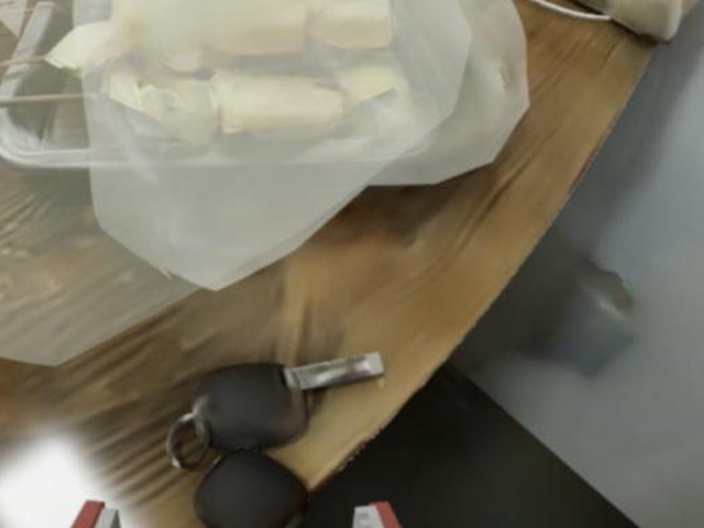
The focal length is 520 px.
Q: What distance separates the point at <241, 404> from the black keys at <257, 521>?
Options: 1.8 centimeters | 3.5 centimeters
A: 3.5 centimeters
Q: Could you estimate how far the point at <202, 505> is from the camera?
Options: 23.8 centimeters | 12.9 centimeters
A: 12.9 centimeters
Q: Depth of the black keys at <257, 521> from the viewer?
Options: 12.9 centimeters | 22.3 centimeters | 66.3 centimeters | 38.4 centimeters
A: 12.9 centimeters
